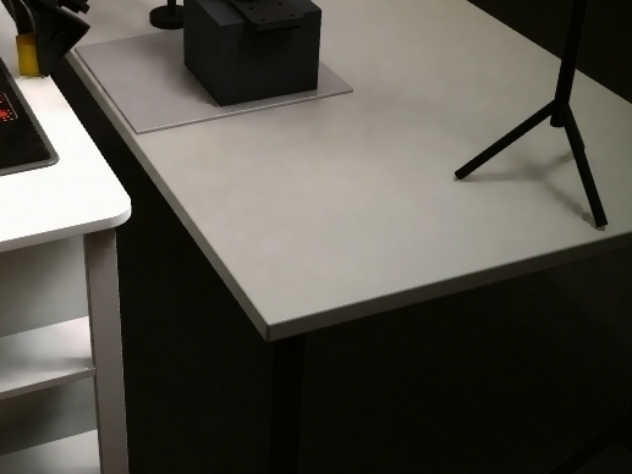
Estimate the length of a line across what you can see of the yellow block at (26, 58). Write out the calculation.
Real size ≈ 5.0 cm
Edge pixels: (22, 34), (30, 76)
Size in the image = √((30 − 22)² + (76 − 34)²) = 43 px
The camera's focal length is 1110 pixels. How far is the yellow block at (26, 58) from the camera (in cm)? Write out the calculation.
Depth = focal length × real size / size in the image = 1110 × 5.0 / 43 = 129.1 cm
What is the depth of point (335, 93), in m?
1.497
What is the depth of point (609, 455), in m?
1.522
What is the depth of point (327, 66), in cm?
156.3
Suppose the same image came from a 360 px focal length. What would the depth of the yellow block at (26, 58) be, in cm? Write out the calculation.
Depth = focal length × real size / size in the image = 360 × 5.0 / 43 = 41.9 cm
